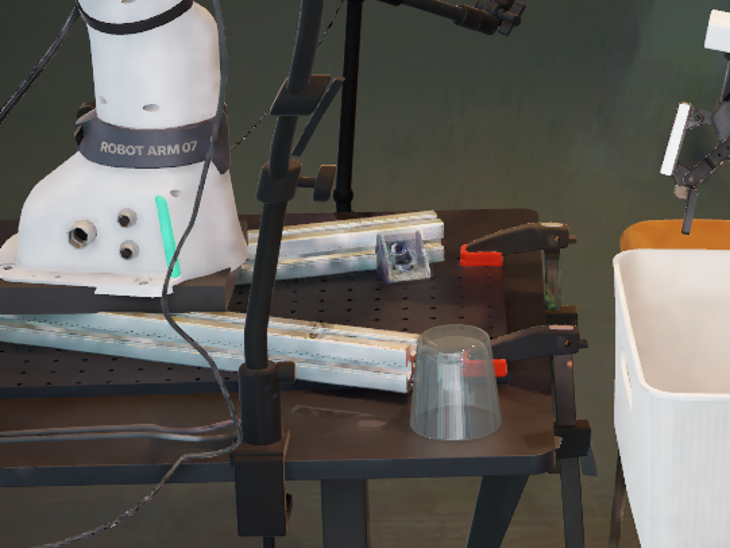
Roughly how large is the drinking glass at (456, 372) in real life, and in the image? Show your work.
Actual size ≈ 10.0 cm
Opposite edges: (456, 323), (456, 441)
Size in the image = 441 - 323 = 118 px
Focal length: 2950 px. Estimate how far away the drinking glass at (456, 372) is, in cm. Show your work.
Depth = focal length * actual size / size in the image = 2950 * 10.0 / 118 = 250.0 cm
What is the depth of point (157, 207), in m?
2.554
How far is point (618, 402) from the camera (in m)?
2.450
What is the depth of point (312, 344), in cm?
251.2
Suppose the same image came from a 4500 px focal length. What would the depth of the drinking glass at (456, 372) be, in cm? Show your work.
Depth = focal length * actual size / size in the image = 4500 * 10.0 / 118 = 381.4 cm
